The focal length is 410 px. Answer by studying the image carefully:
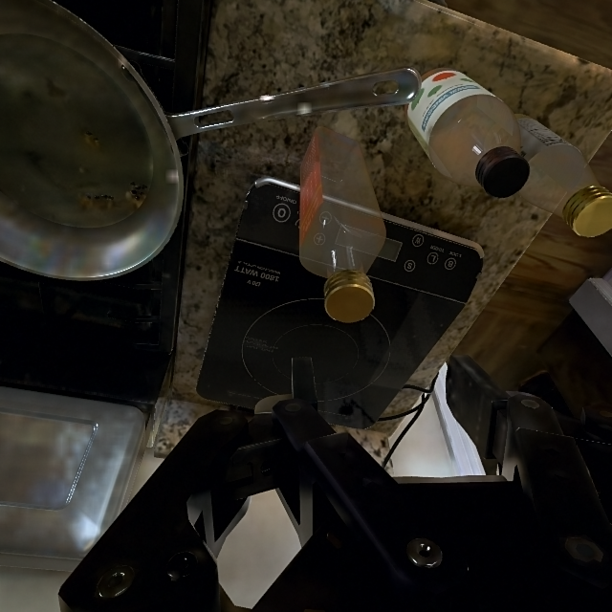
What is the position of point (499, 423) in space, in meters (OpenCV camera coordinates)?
(0.059, 0.036, 0.125)

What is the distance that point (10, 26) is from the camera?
13.67 inches

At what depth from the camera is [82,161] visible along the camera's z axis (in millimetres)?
421

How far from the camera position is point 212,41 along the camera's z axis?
38.4 cm

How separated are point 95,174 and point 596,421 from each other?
0.469m

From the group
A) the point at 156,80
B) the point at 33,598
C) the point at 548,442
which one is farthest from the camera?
the point at 33,598

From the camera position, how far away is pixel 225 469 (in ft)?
0.353

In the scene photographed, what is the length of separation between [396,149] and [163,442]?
553 mm

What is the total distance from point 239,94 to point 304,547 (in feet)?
1.404

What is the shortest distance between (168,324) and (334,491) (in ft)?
1.774

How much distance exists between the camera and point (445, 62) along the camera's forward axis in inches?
15.56

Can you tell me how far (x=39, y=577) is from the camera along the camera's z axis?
0.516 metres

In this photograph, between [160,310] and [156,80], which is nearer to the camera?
[156,80]

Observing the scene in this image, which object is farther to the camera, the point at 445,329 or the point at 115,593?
the point at 445,329

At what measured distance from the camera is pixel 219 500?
4.35 inches

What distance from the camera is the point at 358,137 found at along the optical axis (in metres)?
0.439

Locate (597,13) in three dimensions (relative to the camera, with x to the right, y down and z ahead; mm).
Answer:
(788, -791, 1113)
